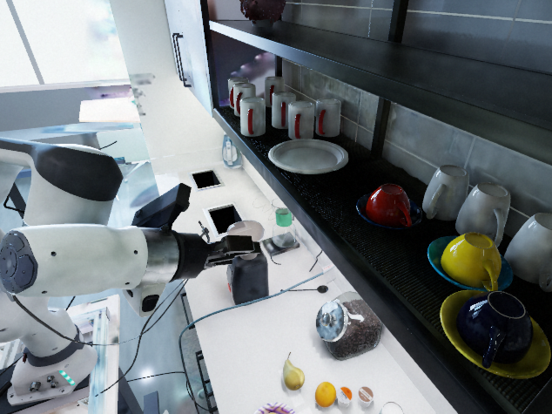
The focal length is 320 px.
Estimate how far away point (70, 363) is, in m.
0.93
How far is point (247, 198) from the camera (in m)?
1.98
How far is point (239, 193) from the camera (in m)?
2.03
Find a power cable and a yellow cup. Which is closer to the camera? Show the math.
Power cable: pixel (326, 273), depth ≈ 121.4 cm
Yellow cup: pixel (459, 256), depth ≈ 52.0 cm
Depths: 52.0 < 121.4
Closer: yellow cup
